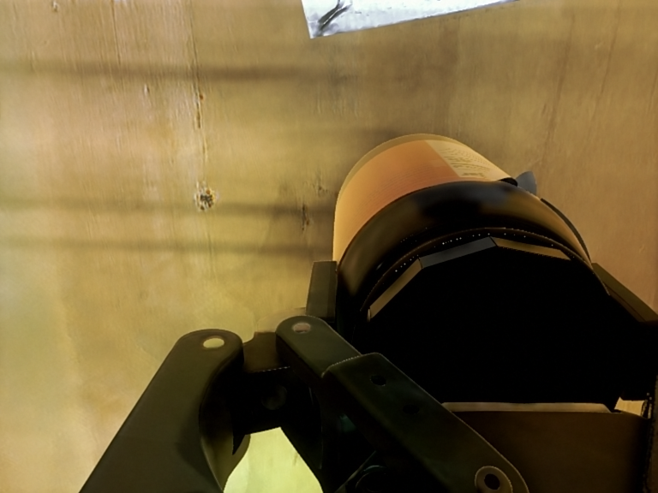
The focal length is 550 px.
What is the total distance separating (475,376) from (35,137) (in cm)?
22.4

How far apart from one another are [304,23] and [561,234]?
15.5 centimetres

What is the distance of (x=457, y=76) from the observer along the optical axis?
0.794 feet

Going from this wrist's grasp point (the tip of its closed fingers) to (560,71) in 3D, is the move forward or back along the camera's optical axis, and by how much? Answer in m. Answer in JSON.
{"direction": "forward", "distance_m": 0.070}

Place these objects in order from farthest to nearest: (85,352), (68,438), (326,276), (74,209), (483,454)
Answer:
1. (68,438)
2. (85,352)
3. (74,209)
4. (326,276)
5. (483,454)

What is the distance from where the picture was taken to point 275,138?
9.91 inches

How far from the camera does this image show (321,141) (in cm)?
25.2

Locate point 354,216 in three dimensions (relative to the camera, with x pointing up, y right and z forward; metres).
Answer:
(0.009, 0.008, 0.163)

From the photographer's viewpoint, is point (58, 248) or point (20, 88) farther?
point (58, 248)

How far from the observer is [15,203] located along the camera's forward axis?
263mm

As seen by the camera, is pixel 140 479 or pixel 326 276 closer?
pixel 140 479

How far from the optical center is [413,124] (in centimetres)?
25.0

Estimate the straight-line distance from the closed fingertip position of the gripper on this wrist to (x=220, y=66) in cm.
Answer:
14.2

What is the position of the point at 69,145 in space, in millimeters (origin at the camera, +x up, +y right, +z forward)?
(47, -120, 253)

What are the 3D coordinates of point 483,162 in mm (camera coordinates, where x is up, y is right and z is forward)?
(27, 49, 173)

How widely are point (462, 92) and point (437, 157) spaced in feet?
0.287

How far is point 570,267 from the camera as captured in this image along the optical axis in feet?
0.364

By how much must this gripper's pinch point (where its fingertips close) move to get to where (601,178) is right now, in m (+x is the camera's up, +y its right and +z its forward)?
(0.043, 0.092, 0.087)

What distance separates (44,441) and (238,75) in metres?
0.235

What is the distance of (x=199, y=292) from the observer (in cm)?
28.0

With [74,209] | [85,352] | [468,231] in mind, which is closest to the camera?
[468,231]

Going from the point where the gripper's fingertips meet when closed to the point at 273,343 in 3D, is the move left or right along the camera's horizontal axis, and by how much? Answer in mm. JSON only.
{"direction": "left", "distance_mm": 49}

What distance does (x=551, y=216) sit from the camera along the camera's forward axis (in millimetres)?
135

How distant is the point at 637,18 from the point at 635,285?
12.8 cm

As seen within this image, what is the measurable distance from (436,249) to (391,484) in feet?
0.169

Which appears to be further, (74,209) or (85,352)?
(85,352)

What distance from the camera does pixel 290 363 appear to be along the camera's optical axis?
113mm
